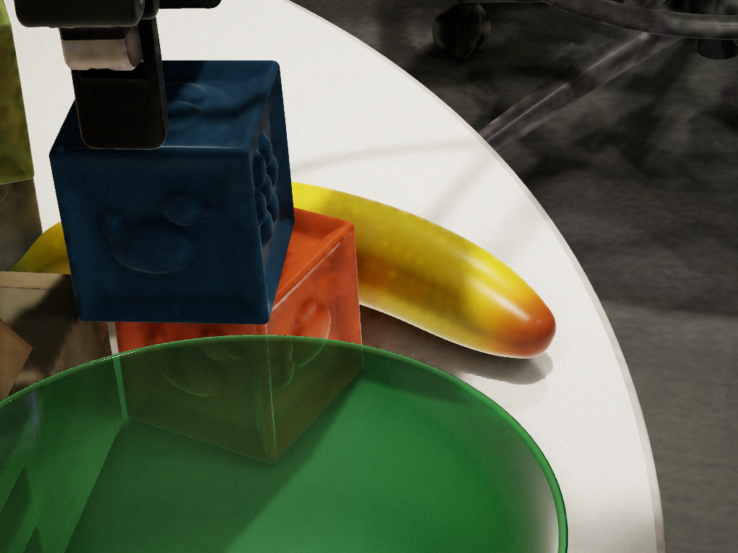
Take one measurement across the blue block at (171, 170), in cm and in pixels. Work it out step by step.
Physical size ≈ 7.5 cm
Endpoints: (171, 60), (171, 322)
Size in pixels = 322 - 60 = 262 px
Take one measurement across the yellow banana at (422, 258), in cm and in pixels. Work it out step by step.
Physical size ≈ 3.2 cm
Endpoints: (398, 318), (437, 224)
Size in pixels = √((437 - 398)² + (318 - 224)²) = 102 px
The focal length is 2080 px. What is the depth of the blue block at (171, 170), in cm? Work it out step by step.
Distance = focal length × physical size / size in pixels = 2080 × 7.5 / 262 = 59.5 cm
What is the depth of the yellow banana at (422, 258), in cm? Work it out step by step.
Distance = focal length × physical size / size in pixels = 2080 × 3.2 / 102 = 65.3 cm
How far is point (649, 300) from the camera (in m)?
1.961
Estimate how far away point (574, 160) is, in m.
2.188
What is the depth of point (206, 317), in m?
0.575
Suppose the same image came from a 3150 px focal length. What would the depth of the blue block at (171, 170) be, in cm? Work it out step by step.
Distance = focal length × physical size / size in pixels = 3150 × 7.5 / 262 = 90.2 cm
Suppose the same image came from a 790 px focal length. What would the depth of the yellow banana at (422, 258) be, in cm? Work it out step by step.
Distance = focal length × physical size / size in pixels = 790 × 3.2 / 102 = 24.8 cm
